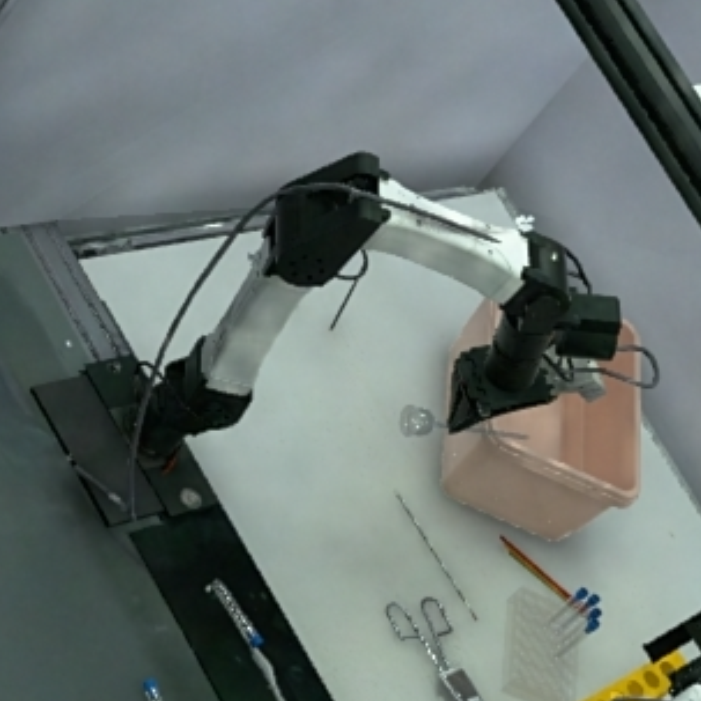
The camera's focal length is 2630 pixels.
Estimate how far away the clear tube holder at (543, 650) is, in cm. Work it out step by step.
True span ≈ 8.9 cm
Edges: (504, 648), (578, 653)
Span in pixels = √((578 − 504)² + (653 − 648)²) = 74 px
Depth = focal length × true span ÷ span in pixels = 2630 × 8.9 ÷ 74 = 316.3 cm
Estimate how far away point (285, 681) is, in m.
2.789
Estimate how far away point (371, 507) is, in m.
3.021
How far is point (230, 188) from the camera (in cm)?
316.3
